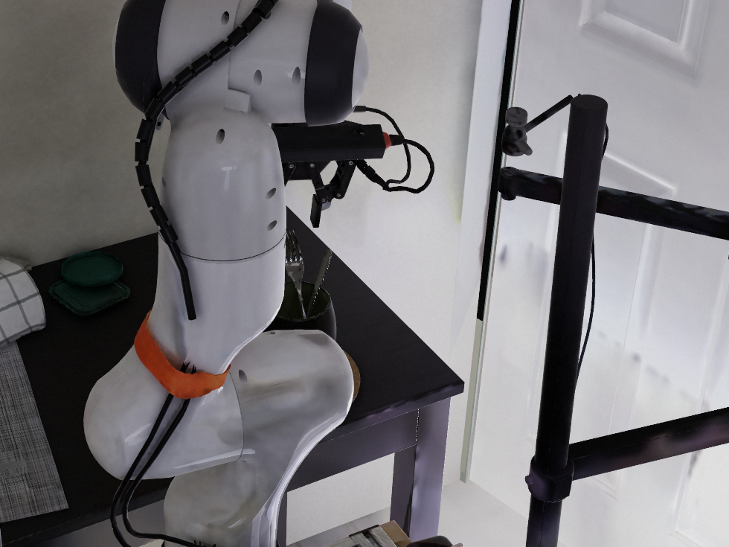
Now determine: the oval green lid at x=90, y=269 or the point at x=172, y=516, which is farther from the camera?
The oval green lid at x=90, y=269.
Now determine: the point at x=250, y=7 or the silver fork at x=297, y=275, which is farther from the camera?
The silver fork at x=297, y=275.
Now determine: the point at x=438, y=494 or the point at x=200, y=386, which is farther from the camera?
The point at x=438, y=494.
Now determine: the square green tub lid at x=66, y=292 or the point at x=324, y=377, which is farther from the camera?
The square green tub lid at x=66, y=292.
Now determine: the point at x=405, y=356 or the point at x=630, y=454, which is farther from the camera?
The point at x=405, y=356.
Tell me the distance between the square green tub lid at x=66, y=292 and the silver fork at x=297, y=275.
0.36 m.
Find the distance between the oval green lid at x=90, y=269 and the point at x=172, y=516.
0.79 m.
